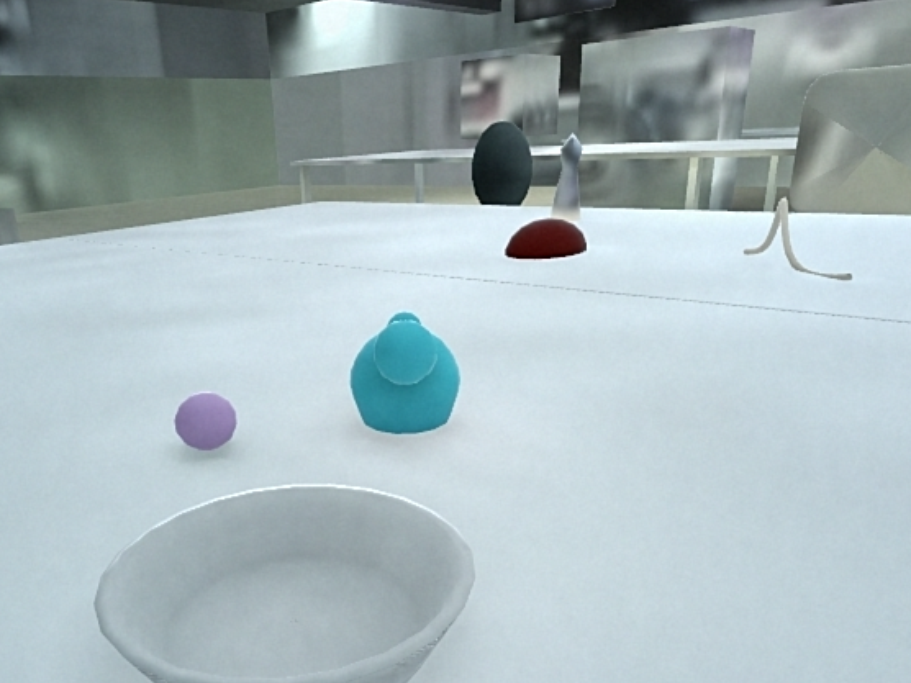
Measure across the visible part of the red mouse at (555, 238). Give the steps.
Physical size: about 7.8 cm
Edge pixels: (511, 238), (584, 238)
Size in pixels = 584 - 511 = 73 px
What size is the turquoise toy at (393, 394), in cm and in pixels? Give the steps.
Physical size: about 5.2 cm
Edge pixels: (364, 424), (444, 344)
Size in pixels = sqrt((444 - 364)^2 + (424 - 344)^2) = 113 px
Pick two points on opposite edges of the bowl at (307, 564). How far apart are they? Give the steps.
Physical size: about 9.1 cm
Edge pixels: (95, 608), (463, 608)
Size in pixels = 463 - 95 = 368 px
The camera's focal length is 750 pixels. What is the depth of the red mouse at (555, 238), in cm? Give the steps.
Distance from the camera = focal length * physical size / size in pixels = 750 * 7.8 / 73 = 80.1 cm
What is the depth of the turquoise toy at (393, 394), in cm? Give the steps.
Distance from the camera = focal length * physical size / size in pixels = 750 * 5.2 / 113 = 34.5 cm
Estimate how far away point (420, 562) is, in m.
0.219
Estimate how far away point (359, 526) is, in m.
0.239
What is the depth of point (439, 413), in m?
0.342
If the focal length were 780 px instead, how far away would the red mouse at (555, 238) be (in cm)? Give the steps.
Distance from the camera = focal length * physical size / size in pixels = 780 * 7.8 / 73 = 83.3 cm
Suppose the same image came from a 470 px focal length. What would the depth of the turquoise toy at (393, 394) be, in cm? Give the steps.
Distance from the camera = focal length * physical size / size in pixels = 470 * 5.2 / 113 = 21.6 cm
